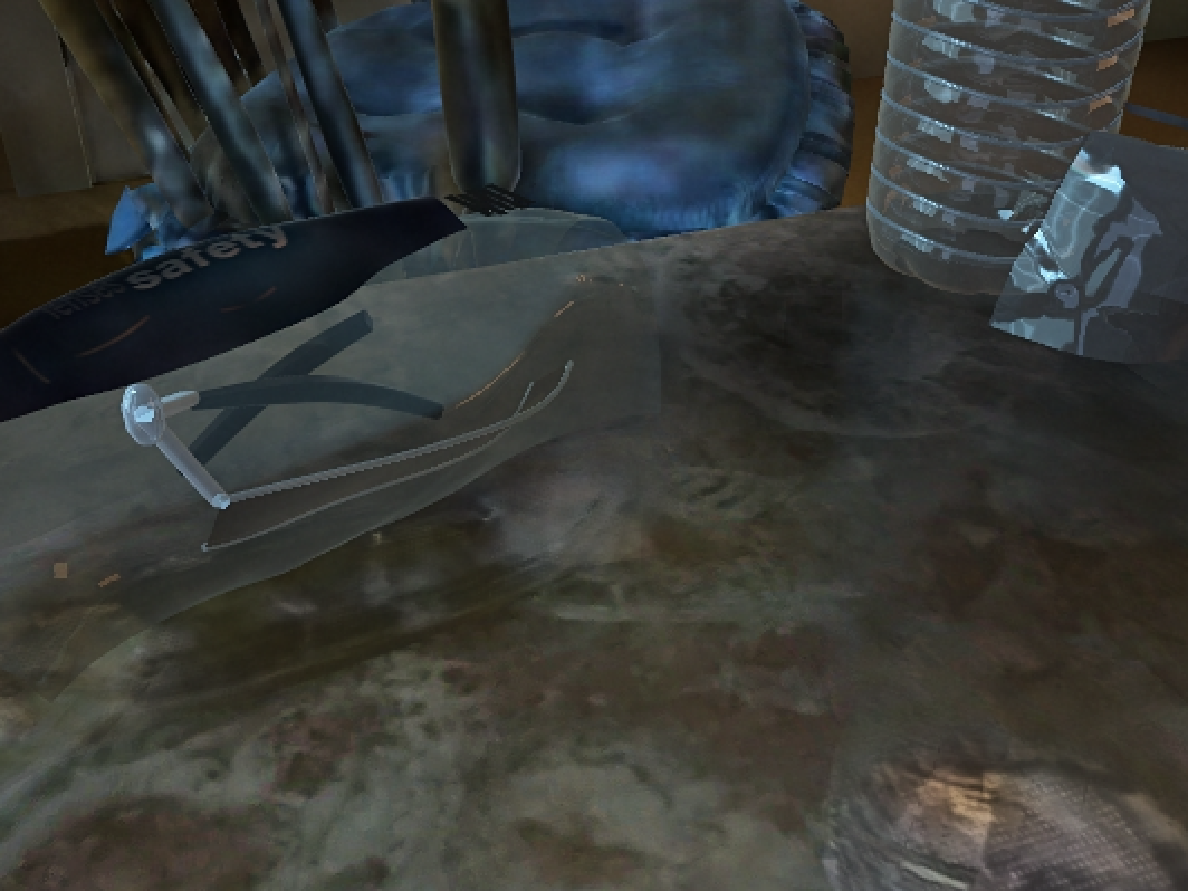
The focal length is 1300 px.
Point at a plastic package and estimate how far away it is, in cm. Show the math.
Pixel: (447, 358)
Endpoints: (193, 243), (338, 546)
Size in pixels = √((338 - 193)² + (546 - 243)²) = 336 px
Actual size ≈ 6.1 cm
Distance from the camera = focal length · actual size / size in pixels = 1300 · 6.1 / 336 = 23.6 cm
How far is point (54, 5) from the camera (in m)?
0.632
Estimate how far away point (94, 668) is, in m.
0.237
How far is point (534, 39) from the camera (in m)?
0.827
